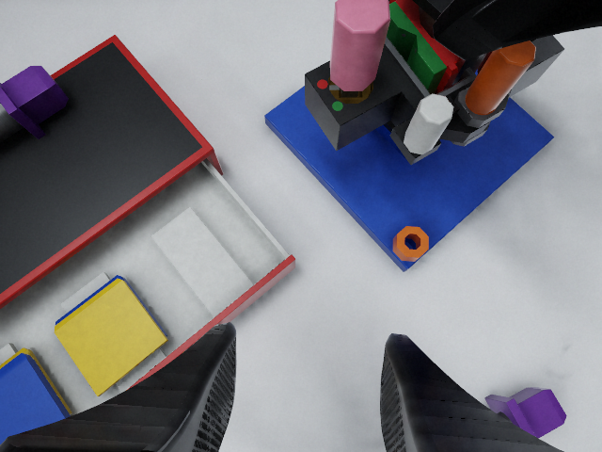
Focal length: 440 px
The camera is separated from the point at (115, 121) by 27.9 cm.
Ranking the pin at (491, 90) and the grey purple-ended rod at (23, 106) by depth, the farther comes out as the grey purple-ended rod.
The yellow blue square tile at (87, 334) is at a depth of 26.2 cm.
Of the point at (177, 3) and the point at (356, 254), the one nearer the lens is the point at (356, 254).
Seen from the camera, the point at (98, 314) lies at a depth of 26.6 cm.
